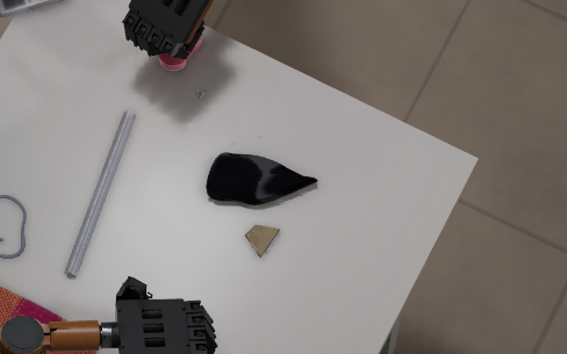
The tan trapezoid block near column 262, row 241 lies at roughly 4.50 metres from the camera.
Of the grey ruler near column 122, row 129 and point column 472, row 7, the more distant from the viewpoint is point column 472, row 7.
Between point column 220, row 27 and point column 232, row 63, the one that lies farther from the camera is point column 220, row 27.
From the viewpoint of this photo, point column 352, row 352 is 4.44 metres away.
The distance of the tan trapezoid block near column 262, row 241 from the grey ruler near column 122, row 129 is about 0.33 metres.
